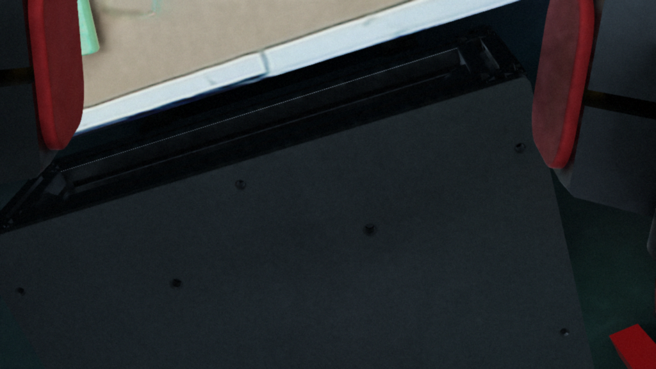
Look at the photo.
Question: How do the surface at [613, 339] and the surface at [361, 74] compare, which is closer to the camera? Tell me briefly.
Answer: Should be the surface at [361, 74].

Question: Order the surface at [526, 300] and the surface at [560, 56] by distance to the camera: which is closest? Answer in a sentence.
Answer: The closer one is the surface at [560, 56].

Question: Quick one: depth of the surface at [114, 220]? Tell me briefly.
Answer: About 66 cm.

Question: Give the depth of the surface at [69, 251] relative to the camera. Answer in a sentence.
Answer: I'd say 67 cm.

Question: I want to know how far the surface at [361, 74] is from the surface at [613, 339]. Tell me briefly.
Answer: Straight line: 71 cm.

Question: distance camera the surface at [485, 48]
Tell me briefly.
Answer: Roughly 71 cm.

